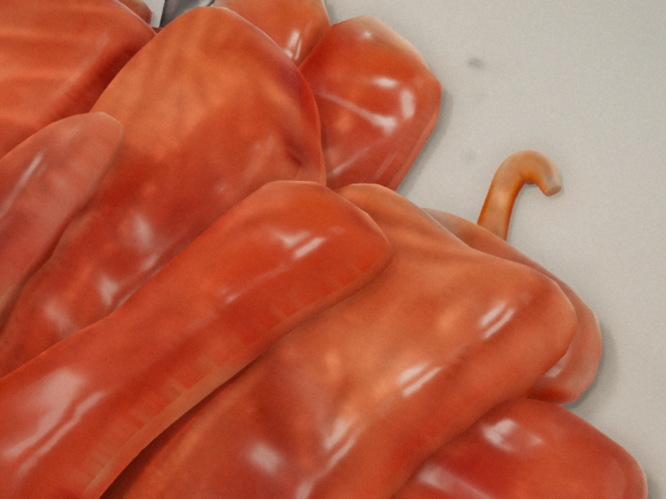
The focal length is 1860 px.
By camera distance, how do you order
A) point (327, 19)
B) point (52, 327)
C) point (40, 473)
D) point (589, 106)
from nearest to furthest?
point (40, 473), point (52, 327), point (589, 106), point (327, 19)

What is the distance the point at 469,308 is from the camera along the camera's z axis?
1.182ft

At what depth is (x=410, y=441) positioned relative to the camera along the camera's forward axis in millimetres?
355

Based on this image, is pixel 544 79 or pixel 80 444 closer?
pixel 80 444

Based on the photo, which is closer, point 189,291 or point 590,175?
point 189,291

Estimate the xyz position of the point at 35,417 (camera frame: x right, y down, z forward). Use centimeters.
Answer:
(-5.6, 3.2, 35.2)

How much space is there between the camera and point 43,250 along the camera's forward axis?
38.3 cm

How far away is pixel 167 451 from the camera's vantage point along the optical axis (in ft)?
1.196

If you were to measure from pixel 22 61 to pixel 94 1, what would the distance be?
2.2 centimetres

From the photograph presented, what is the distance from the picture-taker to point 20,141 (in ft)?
1.326

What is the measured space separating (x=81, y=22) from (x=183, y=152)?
0.050 metres

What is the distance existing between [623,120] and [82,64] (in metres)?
0.119

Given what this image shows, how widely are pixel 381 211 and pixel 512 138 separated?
4.5 centimetres

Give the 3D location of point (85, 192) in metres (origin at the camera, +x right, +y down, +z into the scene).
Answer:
(-0.052, -0.012, 0.387)

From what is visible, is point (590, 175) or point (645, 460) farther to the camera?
point (590, 175)

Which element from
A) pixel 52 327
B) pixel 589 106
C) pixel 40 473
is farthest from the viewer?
pixel 589 106

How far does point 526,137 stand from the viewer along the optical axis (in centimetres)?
40.7

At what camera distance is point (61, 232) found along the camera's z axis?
386mm

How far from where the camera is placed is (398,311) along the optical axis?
1.196 ft

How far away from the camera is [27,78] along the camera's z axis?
0.412 metres

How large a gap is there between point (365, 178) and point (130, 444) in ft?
0.286

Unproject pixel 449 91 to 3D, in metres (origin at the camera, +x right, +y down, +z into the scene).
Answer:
(0.026, -0.036, 0.421)

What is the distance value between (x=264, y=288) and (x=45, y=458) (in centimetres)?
5.3
